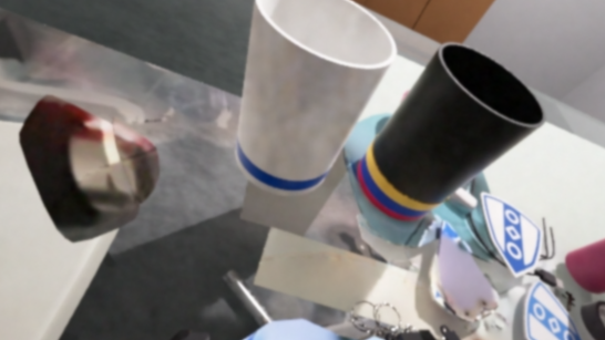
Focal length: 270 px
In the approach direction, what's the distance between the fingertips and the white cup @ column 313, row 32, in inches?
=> 5.4 inches
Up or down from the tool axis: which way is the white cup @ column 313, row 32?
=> up
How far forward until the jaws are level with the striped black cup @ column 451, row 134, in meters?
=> 0.102 meters
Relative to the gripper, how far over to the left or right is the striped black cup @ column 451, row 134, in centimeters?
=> 10.5 centimeters to the right
